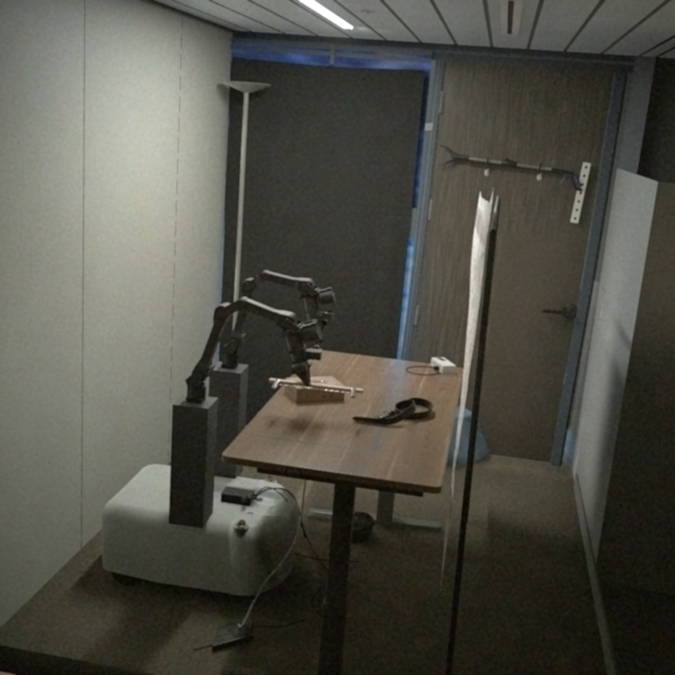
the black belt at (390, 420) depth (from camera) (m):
3.29
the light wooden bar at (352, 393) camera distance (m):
3.21
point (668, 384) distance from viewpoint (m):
3.74
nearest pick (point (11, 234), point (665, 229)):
point (11, 234)
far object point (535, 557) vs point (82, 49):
point (535, 557)
